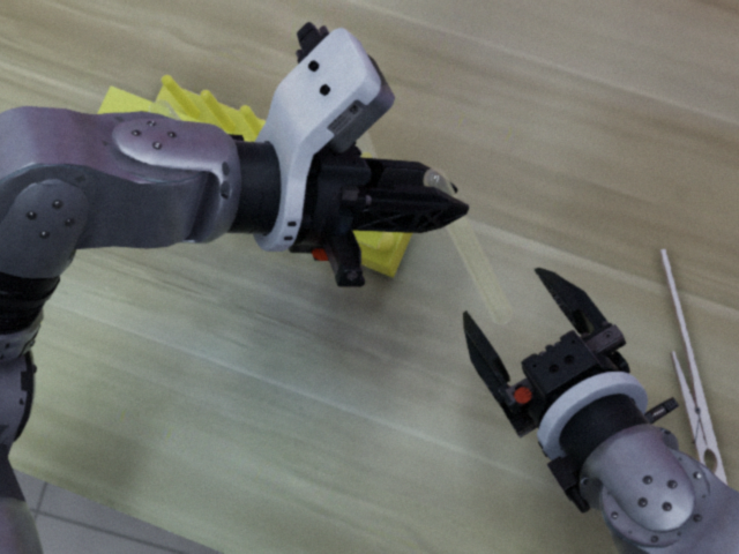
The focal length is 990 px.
The segment joining the wooden test tube holder at (701, 427) and the clear test tube at (482, 279) has a length of 226 mm.
Looking at the wooden test tube holder at (701, 427) and the clear test tube at (482, 279), the camera sits closer to the clear test tube.
Measured from the camera, pixel (431, 486) is 740 mm away.
The depth of pixel (691, 375) is 728 mm.
Pixel (398, 351) lies at a distance from pixel (587, 1) of about 319 mm.
From pixel (691, 375) to pixel (583, 532) it is 140 mm.
In camera coordinates, pixel (587, 1) has a depth of 794 mm.
